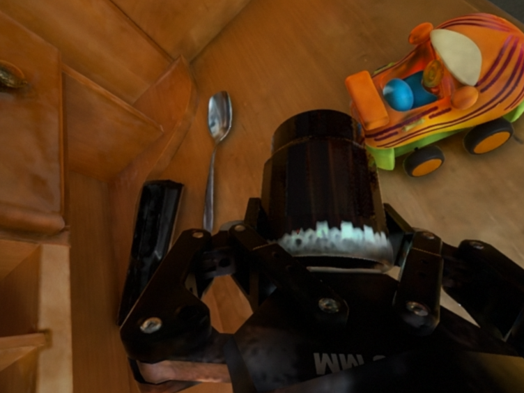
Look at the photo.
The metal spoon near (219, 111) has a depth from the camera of thirty-five centimetres.
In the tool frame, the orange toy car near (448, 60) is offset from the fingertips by eight centimetres to the right, nine centimetres up and four centimetres forward.
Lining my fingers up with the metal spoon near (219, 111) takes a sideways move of ten centimetres to the left.
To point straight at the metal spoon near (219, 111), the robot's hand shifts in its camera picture up.
